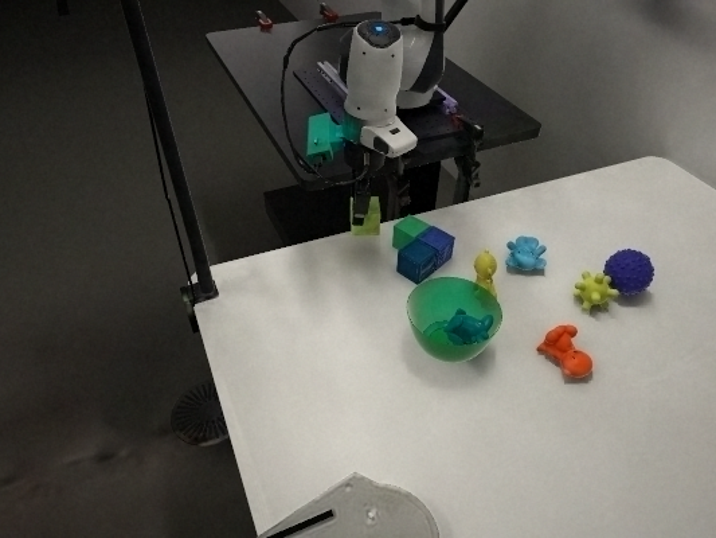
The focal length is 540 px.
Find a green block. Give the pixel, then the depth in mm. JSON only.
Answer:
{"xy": [410, 230], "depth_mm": 1061}

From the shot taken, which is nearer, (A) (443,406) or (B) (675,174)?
(A) (443,406)

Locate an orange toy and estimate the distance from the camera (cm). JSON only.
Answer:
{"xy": [559, 346], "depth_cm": 87.8}

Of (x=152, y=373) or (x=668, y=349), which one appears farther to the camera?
(x=152, y=373)

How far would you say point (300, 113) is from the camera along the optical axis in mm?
1301

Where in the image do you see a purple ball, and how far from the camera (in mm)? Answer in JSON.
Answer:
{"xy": [640, 275], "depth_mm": 954}

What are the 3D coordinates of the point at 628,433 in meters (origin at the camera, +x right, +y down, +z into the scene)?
(0.398, 0.243, 0.796)

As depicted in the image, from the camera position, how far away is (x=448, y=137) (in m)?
1.223

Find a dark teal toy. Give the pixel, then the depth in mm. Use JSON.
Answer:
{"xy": [466, 324], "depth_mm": 875}

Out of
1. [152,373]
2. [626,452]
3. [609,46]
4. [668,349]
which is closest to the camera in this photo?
[626,452]

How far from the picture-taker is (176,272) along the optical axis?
1.943 m

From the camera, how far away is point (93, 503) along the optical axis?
132.8 centimetres

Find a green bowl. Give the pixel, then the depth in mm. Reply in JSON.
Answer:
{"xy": [426, 323], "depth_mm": 936}

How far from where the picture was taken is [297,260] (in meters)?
1.073

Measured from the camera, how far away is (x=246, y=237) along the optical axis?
6.871 feet

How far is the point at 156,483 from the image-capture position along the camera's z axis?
4.483 feet

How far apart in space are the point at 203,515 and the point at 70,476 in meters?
0.366

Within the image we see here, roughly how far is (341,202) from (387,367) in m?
1.111

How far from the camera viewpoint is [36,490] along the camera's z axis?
53.20 inches

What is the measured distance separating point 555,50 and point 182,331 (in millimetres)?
1454

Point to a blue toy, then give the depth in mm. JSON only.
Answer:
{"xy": [520, 260], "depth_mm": 1036}

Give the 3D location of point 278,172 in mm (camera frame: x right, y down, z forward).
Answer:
(-354, -430, 2436)

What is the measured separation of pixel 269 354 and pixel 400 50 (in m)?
0.523
